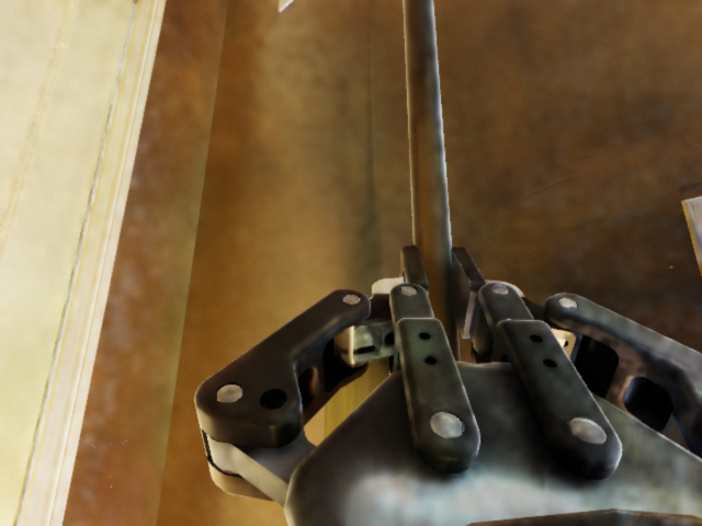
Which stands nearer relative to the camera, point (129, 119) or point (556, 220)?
point (556, 220)

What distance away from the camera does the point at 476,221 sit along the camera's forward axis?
0.493 metres

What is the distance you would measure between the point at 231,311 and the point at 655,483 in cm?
80.7

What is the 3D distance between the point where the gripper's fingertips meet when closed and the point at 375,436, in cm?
10.3

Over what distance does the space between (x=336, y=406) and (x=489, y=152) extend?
0.400m

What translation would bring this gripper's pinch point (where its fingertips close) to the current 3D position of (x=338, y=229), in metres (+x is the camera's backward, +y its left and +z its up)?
(-0.489, 0.056, 0.057)

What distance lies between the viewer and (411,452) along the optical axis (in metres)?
0.075

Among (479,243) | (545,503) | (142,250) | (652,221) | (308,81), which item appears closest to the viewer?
(545,503)

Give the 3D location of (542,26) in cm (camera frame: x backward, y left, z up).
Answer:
(-49.6, -24.0, 29.7)

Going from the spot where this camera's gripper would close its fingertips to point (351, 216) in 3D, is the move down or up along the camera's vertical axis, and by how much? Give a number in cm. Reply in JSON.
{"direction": "up", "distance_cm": 7.8}

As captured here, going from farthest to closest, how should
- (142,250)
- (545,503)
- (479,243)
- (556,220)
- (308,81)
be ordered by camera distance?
(142,250), (308,81), (479,243), (556,220), (545,503)

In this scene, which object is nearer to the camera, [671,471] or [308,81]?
[671,471]

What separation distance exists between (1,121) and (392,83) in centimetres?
74.9

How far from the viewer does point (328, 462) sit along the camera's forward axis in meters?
0.073

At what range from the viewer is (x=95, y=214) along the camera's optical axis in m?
0.836

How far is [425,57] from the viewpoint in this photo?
18.8 cm

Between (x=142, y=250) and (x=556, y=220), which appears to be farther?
(x=142, y=250)

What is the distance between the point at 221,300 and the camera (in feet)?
2.806

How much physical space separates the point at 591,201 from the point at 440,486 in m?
0.428

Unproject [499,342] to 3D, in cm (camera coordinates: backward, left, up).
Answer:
(-10.5, -3.9, -2.1)

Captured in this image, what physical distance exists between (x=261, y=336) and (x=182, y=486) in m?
0.355

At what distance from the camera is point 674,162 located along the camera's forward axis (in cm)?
37.2

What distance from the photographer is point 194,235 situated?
1.008 m

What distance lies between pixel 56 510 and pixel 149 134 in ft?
2.622

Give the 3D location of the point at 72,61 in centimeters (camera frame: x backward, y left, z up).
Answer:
(-87.1, 61.3, 44.3)

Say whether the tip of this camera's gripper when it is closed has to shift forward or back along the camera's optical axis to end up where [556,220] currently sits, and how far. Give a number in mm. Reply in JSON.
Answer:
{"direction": "forward", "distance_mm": 259}

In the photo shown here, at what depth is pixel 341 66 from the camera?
76.3 centimetres
